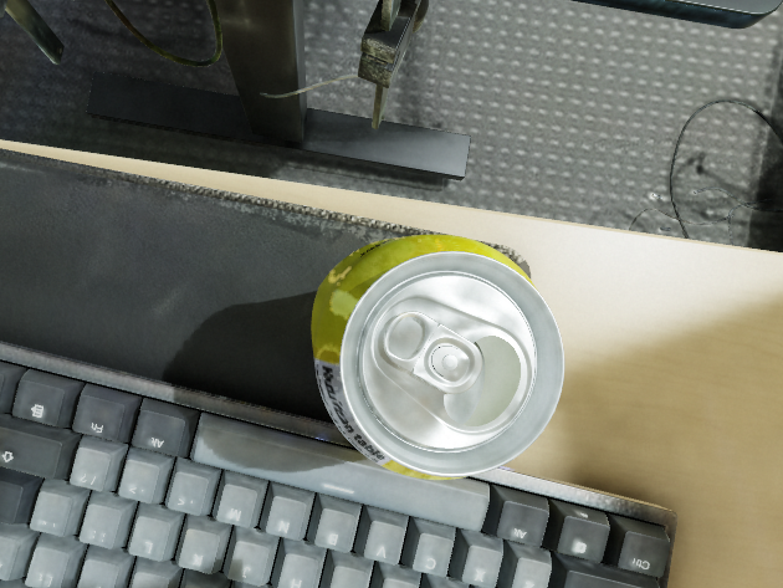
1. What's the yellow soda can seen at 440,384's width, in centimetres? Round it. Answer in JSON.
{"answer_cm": 6}
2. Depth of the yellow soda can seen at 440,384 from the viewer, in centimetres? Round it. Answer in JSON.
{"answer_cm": 15}
